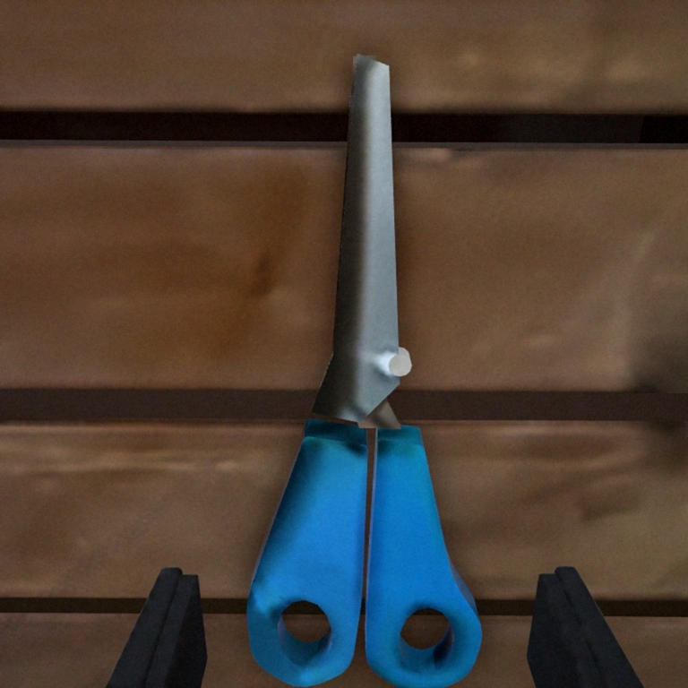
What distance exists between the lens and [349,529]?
0.15 m

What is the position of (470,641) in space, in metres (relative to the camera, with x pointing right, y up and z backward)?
(0.033, -0.077, -0.161)

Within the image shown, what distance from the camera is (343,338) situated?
0.13 meters

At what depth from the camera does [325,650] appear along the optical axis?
0.17 meters

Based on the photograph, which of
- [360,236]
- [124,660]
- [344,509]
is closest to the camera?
[124,660]

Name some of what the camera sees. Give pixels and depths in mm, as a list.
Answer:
- blue scissors [308,564]: 152 mm

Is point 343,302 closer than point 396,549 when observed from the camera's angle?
Yes

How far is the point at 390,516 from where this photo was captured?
146 mm

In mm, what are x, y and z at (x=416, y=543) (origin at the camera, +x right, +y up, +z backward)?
(17, -48, -149)

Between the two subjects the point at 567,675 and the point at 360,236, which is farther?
the point at 360,236

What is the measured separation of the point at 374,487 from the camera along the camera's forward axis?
0.482 feet

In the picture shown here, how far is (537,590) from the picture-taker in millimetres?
119

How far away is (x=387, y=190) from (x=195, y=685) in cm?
10.0

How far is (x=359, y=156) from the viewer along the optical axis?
0.12 metres

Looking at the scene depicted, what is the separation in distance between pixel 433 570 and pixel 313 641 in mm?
45

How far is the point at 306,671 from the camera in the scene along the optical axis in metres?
0.17
